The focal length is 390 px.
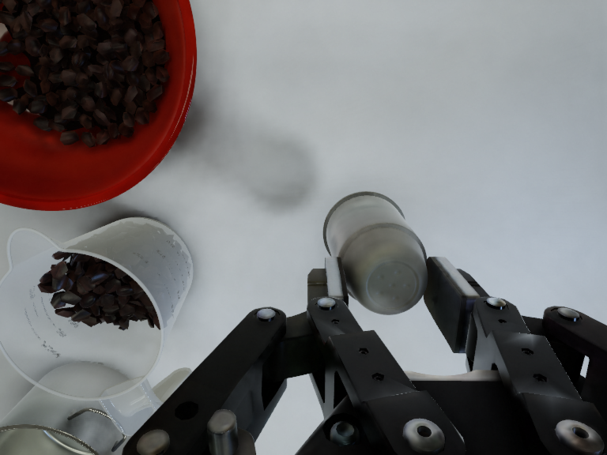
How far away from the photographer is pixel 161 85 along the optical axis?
225mm

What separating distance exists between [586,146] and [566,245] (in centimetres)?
6.8

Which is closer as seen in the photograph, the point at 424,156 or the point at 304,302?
the point at 424,156

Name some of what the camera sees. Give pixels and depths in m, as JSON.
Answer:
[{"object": "grey container", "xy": [389, 242], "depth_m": 0.149}, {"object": "beans", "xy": [50, 78], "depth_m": 0.227}]

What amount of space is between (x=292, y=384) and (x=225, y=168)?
0.171 m

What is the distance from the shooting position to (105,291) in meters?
0.233

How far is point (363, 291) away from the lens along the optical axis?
5.86 inches

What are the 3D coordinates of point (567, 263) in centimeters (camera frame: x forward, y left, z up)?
(27.8, -18.7, -2.5)

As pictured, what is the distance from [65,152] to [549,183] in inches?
12.10

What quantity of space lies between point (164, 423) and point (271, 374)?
41 millimetres

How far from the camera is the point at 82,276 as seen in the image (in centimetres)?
22.7

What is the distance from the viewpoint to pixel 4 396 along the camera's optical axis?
0.303 metres

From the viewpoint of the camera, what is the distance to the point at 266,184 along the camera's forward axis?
0.853ft

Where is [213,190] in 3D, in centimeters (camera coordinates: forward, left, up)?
(26.1, 5.9, 2.4)

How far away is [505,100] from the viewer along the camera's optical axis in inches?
9.73

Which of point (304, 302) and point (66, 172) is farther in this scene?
point (304, 302)

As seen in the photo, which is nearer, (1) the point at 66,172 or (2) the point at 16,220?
(1) the point at 66,172

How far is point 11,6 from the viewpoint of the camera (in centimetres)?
21.5
